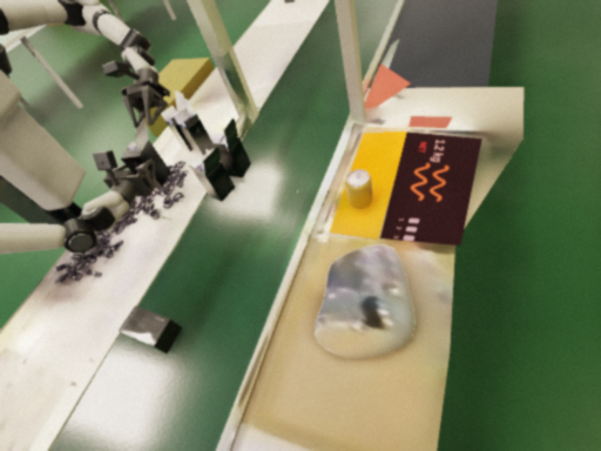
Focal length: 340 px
Along the camera's viewing axis, the printed carton at (414,160) is 98.0 centimeters out.
The camera is separated from pixel (210,87) by 152.9 centimeters.
In this image, pixel (289,81) is behind pixel (510,136) by roughly 46.0 centimeters.
By my estimate, pixel (538,424) is 116.3 centimeters from the camera.
For pixel (511,96) versus pixel (456,39), closer to the camera is pixel (511,96).
